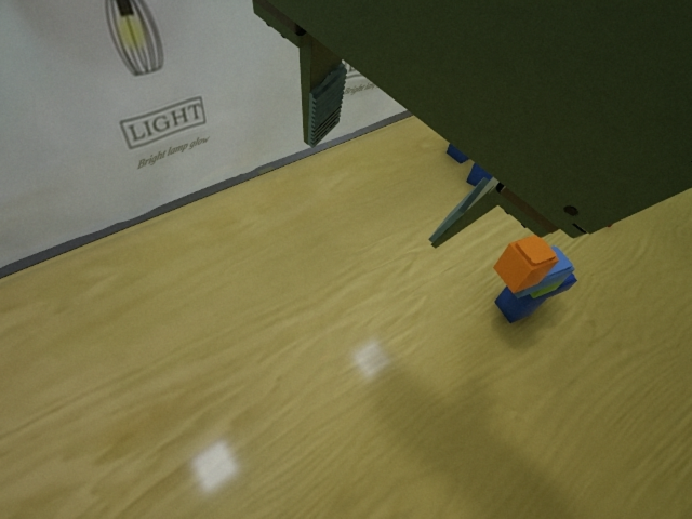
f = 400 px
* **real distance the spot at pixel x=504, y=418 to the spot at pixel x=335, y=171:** 0.392 m
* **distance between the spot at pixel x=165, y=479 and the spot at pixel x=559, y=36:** 0.406 m
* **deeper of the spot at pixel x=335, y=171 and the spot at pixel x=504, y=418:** the spot at pixel x=335, y=171
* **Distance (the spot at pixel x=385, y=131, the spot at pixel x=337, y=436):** 0.482 m
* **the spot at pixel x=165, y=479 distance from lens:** 0.347 m
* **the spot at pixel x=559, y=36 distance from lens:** 0.088 m
